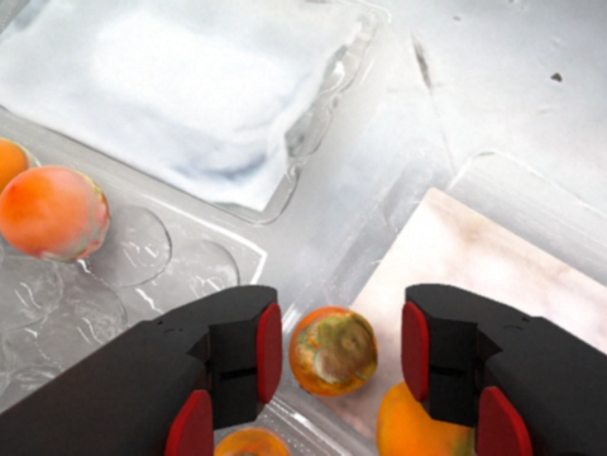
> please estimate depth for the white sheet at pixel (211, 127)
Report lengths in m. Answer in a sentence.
The white sheet at pixel (211, 127) has a depth from the camera of 0.271 metres.
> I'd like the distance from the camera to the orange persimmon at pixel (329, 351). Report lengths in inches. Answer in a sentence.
In camera coordinates, the orange persimmon at pixel (329, 351) has a depth of 7.5 inches.
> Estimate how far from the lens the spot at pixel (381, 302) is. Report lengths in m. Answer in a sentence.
In camera coordinates, the spot at pixel (381, 302) has a depth of 0.234 metres.
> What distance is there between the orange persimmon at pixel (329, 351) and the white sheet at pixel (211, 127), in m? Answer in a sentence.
The segment joining the orange persimmon at pixel (329, 351) and the white sheet at pixel (211, 127) has a length of 0.153 metres.
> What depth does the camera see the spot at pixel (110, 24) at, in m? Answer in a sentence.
The spot at pixel (110, 24) is at a depth of 0.293 metres.
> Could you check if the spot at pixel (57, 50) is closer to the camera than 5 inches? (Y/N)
N
